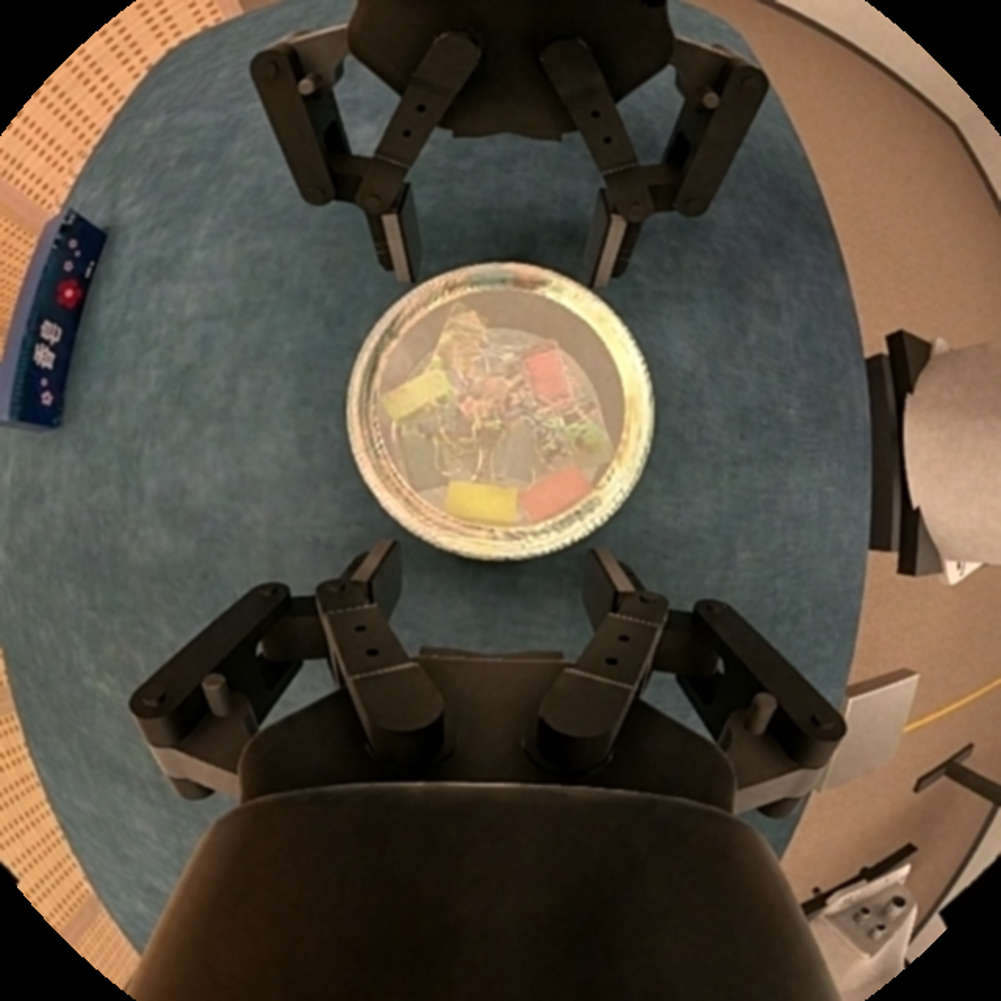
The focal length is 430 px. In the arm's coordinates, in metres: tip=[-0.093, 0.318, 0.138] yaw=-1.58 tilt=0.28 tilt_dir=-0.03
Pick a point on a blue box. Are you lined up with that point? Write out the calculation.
Blue box: at (41, 405)
Going straight down, the gripper lands at: (492, 556)
Offset right in the image ≈ -0.313 m
Offset up in the image ≈ 0.076 m
Image right, in the arm's axes = (cos(yaw), sin(yaw)) = (cos(-1.58), sin(-1.58)) = (-0.009, -1.000)
Image up, in the arm's axes = (-sin(yaw), cos(yaw)) = (1.000, -0.009)
Move = offset right × image right + offset up × image up = -0.313 × (-0.009, -1.000) + 0.076 × (1.000, -0.009) = (0.079, 0.312) m
New position = tip + move = (-0.093, 0.318) + (0.079, 0.312) = (-0.014, 0.630) m
Length of the move = √(0.079² + 0.312²) = 0.322 m
Lined up (within 0.02 m)? 0.322 ≥ 0.02, so no
